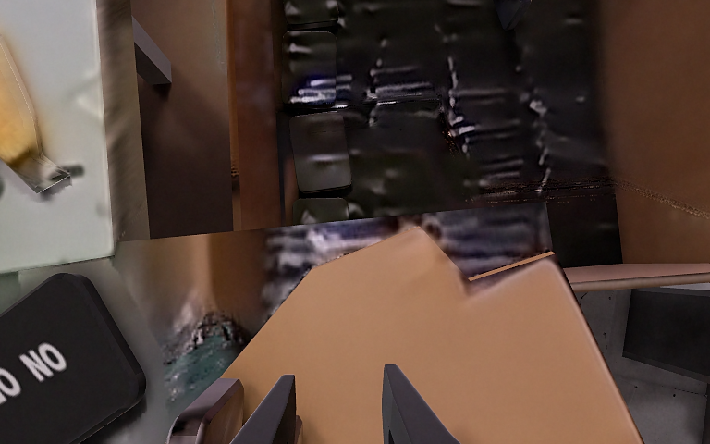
[request] Please tell me the depth of the point at (695, 19) as seen from the camera. Answer in a sentence.
[reply] It's about 0.388 m away.
[request] Please give distance of the dark rounded rectangular block near (311, 83) from the point at (647, 293). Tell me briefly.
[reply] approx 0.622 m
[request] Identify whichever of the dark rounded rectangular block near (311, 83) and the point at (591, 363) lies farther from the camera. Tell me briefly.
[reply] The dark rounded rectangular block near (311, 83), I'd say.
[request] farther from camera: the point at (405, 309) than the point at (603, 242)? Return a boolean.
[reply] false
[request] Compare the depth of the point at (384, 44) and the point at (647, 293); which is closer to the camera? Answer in a sentence.
[reply] That would be the point at (384, 44).
[request] Give me the range from the camera to the point at (411, 66). Tell me briefly.
[reply] Approximately 0.514 m.
[request] What distance is there between the point at (405, 309) and the point at (695, 19)? Tell me briefly.
[reply] Around 0.407 m, point to point.
